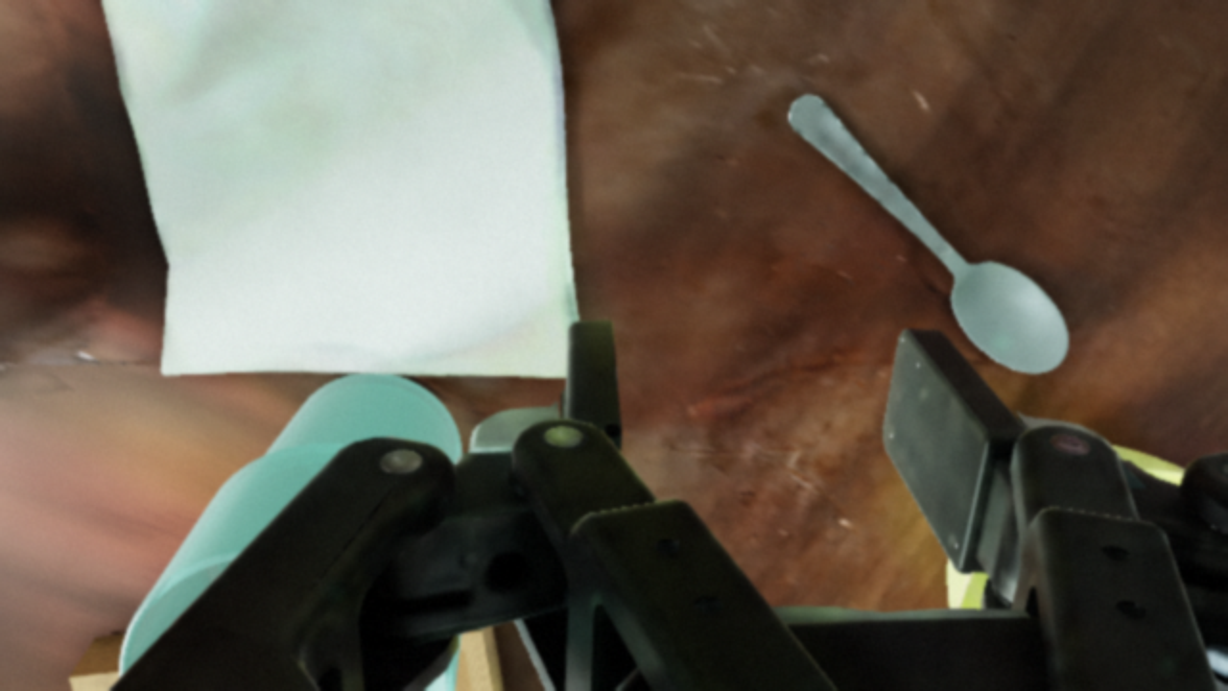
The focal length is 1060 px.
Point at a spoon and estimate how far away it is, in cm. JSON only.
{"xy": [1017, 329], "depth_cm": 38.9}
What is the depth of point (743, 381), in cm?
40.2
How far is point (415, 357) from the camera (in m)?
0.39
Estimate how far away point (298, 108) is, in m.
0.36
